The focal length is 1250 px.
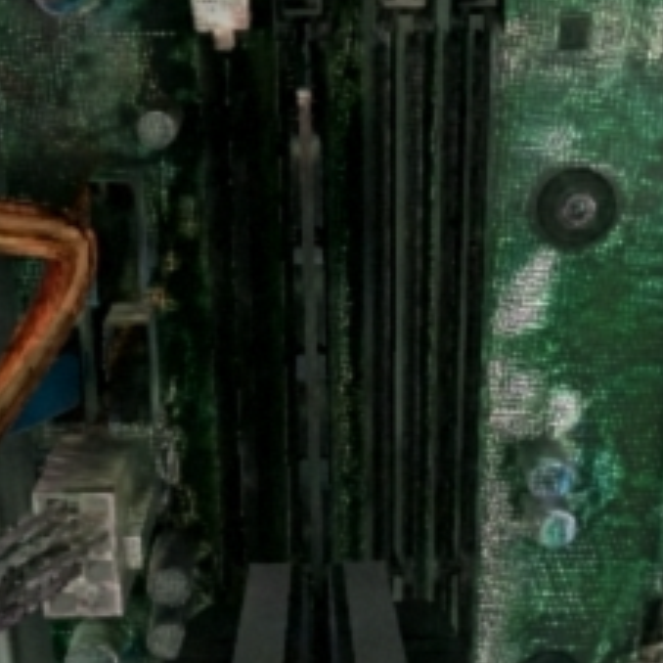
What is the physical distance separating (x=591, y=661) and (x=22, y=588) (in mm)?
91

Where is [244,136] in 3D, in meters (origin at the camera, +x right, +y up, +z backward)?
(-0.011, 0.025, -0.162)

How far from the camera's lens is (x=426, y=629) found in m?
0.141

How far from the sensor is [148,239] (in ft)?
0.559

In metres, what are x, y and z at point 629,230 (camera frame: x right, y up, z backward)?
(0.040, 0.014, -0.171)

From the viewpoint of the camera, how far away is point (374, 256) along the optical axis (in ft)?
0.543

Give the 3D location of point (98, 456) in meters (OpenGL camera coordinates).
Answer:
(-0.032, -0.017, -0.170)

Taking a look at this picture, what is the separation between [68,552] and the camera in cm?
15.7

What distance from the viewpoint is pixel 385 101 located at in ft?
0.521

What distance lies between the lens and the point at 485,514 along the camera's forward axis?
0.185 metres

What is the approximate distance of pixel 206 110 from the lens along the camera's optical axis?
0.528 ft

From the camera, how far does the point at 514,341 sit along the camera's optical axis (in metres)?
0.176

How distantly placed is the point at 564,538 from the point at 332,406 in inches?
1.48

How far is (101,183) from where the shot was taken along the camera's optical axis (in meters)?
0.158
